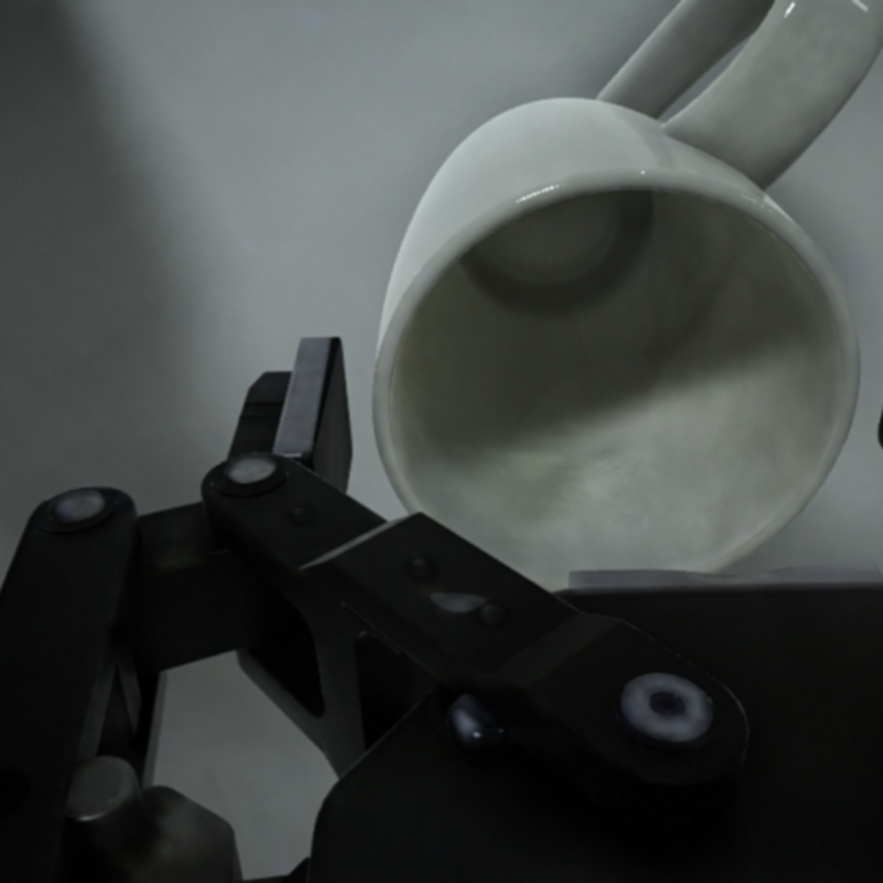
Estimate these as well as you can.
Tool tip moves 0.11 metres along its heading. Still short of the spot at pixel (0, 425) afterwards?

no

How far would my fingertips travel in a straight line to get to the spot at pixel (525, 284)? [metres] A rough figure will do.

roughly 0.07 metres

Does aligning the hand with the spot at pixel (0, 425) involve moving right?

no

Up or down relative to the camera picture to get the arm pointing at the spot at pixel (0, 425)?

down

